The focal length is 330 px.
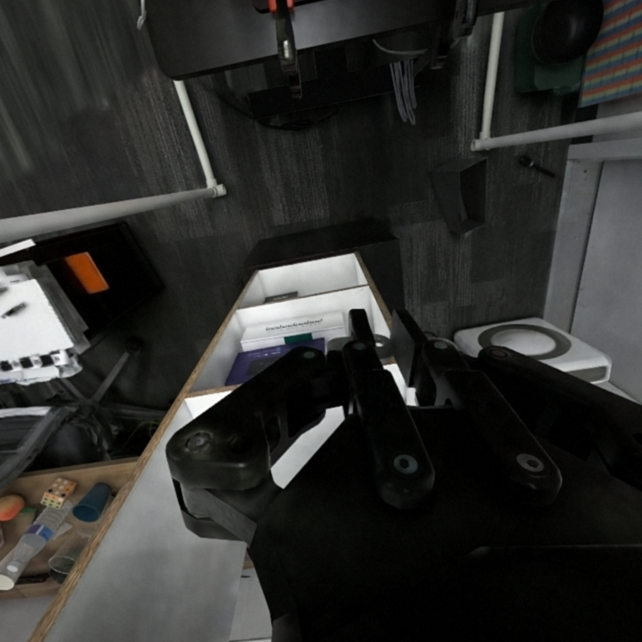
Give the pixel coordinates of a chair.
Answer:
(7, 429)

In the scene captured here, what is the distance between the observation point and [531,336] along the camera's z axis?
136.0 centimetres

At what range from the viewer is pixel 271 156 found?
1.295 meters

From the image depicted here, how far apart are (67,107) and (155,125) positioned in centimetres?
31.4

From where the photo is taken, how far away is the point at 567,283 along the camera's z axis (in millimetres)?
1514

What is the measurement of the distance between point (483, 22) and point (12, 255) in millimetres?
1683

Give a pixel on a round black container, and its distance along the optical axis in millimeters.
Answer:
[567,25], 1013 millimeters

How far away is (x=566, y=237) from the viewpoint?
142.8 cm

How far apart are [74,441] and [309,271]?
108.1cm

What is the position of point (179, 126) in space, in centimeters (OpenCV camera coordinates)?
(-53.4, -73.5, 125.0)

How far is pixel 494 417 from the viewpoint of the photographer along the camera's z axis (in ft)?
0.254

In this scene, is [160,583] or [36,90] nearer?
[160,583]

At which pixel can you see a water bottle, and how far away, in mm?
(38,530), 950 mm

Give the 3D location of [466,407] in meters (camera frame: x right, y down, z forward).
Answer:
(0.037, 0.022, 0.082)

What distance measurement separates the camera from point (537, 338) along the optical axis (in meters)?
1.336

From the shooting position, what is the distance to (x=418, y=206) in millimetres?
1375

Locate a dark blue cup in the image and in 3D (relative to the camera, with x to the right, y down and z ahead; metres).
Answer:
(95, 506), at (-0.656, 0.543, 0.954)

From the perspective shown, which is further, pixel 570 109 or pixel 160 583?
pixel 570 109

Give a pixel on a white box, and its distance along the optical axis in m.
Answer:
(332, 324), 0.651 m

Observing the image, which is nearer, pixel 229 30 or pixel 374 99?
pixel 229 30

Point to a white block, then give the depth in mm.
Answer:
[33,311], 860 mm

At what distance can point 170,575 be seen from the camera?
33.5 centimetres

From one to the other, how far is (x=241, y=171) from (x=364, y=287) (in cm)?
91.9
